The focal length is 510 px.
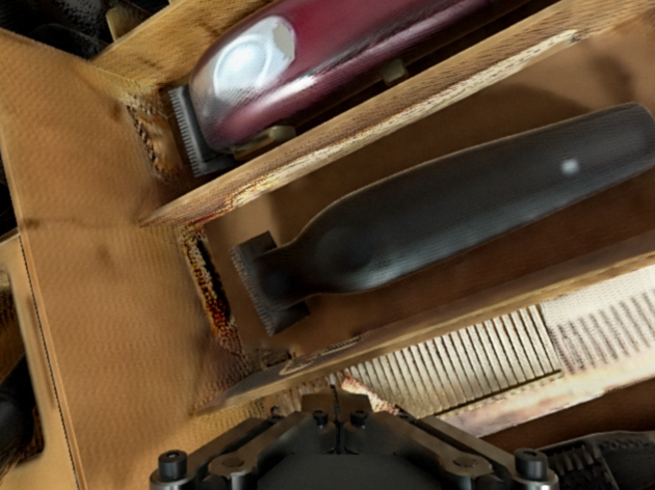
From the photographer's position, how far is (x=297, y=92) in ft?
0.626

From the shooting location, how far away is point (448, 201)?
0.176m

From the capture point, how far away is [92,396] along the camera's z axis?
0.162 meters

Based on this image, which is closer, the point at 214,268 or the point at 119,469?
the point at 119,469

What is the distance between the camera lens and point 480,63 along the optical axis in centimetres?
17.4

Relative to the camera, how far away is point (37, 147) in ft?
0.562

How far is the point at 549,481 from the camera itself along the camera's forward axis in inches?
4.63

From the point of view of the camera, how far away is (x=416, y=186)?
0.584ft

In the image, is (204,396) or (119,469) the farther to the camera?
(204,396)

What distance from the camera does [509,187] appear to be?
0.564ft

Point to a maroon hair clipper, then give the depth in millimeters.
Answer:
[287, 72], 187 millimeters

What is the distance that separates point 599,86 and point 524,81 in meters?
0.026

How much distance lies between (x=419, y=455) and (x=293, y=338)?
0.115 meters

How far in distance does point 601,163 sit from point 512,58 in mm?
49

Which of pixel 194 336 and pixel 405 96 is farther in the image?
pixel 194 336

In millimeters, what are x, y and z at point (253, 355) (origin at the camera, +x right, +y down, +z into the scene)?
(-36, 50, 250)

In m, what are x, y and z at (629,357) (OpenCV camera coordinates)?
(0.105, 0.037, 0.197)

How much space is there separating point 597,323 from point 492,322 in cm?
3.6

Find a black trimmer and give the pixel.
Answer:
(373,253)
